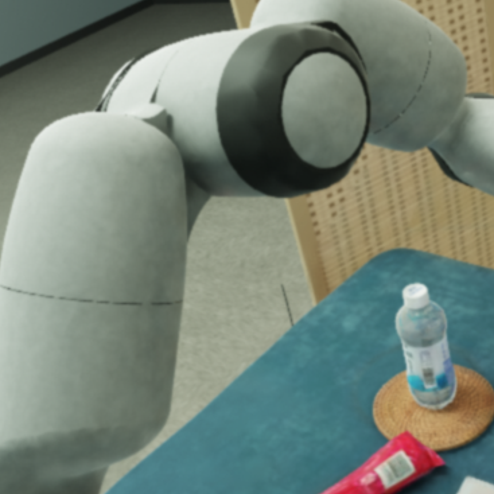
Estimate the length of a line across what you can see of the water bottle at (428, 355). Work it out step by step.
Actual size ≈ 5.5 cm
Edge pixels: (405, 359), (449, 352)
Apparent size = sqrt((449 - 405)^2 + (359 - 352)^2) = 45 px
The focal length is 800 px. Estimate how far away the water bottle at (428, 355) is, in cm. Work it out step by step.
Distance = focal length * actual size / apparent size = 800 * 5.5 / 45 = 97.8 cm
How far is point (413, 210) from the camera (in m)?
1.50
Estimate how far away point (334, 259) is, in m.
1.45
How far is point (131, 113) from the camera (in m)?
0.51
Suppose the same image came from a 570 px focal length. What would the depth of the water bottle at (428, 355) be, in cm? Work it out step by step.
Distance = focal length * actual size / apparent size = 570 * 5.5 / 45 = 69.7 cm
